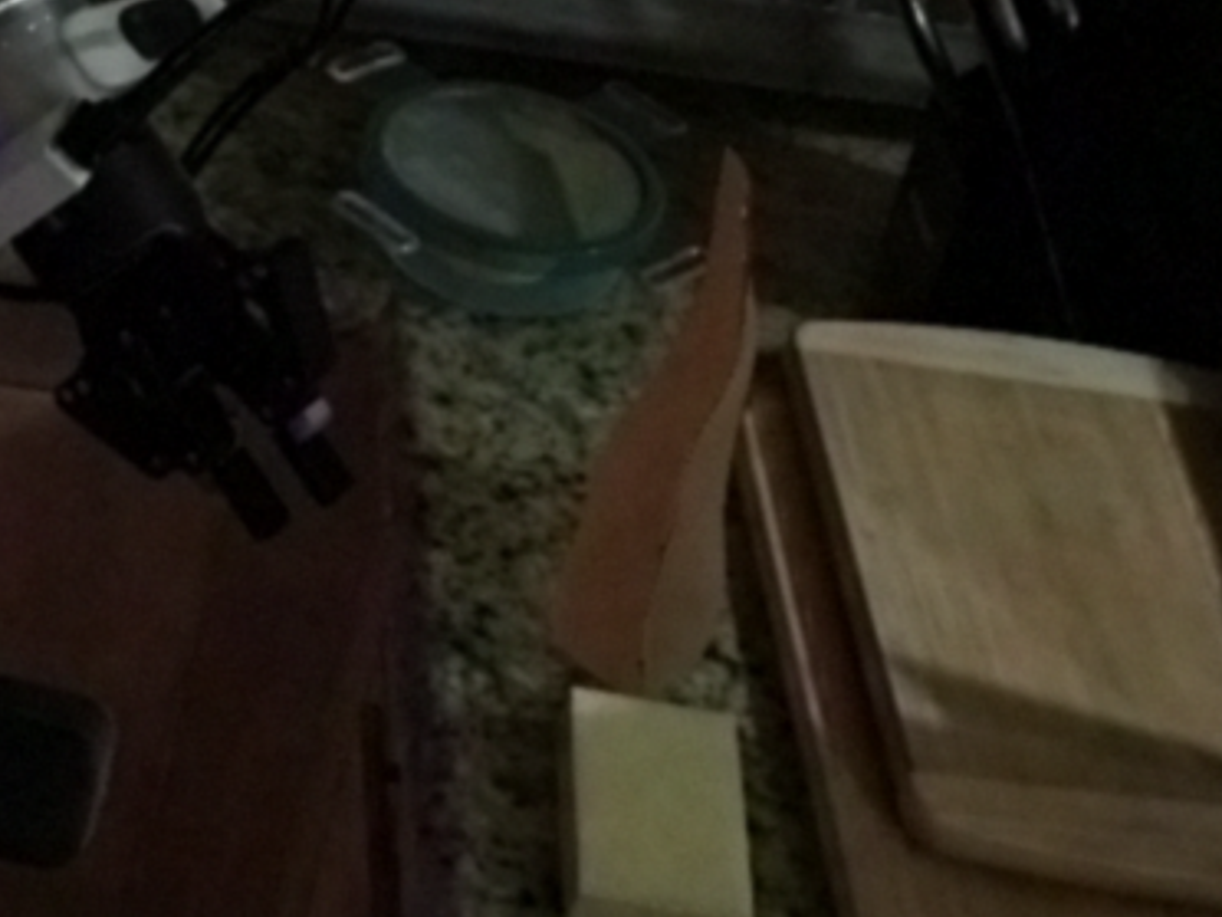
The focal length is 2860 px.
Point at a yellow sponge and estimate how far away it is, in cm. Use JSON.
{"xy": [632, 829], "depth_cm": 108.7}
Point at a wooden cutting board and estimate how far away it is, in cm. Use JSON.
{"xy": [1003, 573], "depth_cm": 125.3}
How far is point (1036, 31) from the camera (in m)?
1.374
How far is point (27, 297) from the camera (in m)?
1.145
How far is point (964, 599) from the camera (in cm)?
123.1
